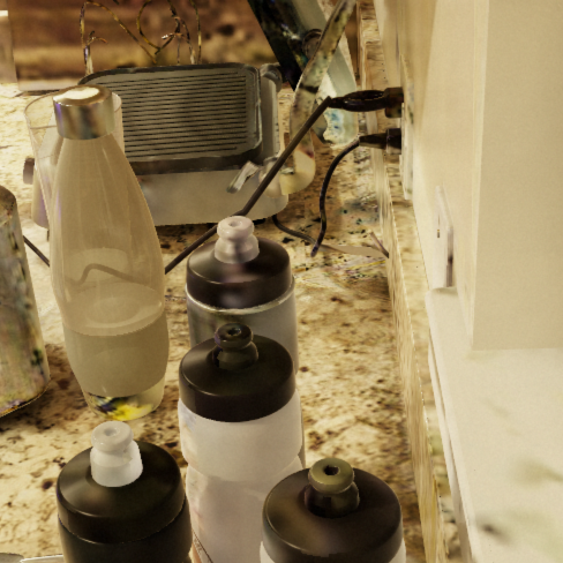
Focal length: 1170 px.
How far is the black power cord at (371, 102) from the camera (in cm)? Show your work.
Actual size ≈ 6.4 cm
Edges: (332, 102), (403, 102)
Apparent size = 403 − 332 = 71 px
Depth = focal length × actual size ÷ apparent size = 1170 × 6.4 ÷ 71 = 105.5 cm
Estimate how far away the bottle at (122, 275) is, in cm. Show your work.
Actual size ≈ 9.0 cm
Edges: (52, 284), (164, 271)
Apparent size = √((164 − 52)² + (284 − 271)²) = 113 px
Depth = focal length × actual size ÷ apparent size = 1170 × 9.0 ÷ 113 = 93.2 cm
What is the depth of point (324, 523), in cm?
54.3
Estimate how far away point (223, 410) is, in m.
0.641
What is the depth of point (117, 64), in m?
1.645
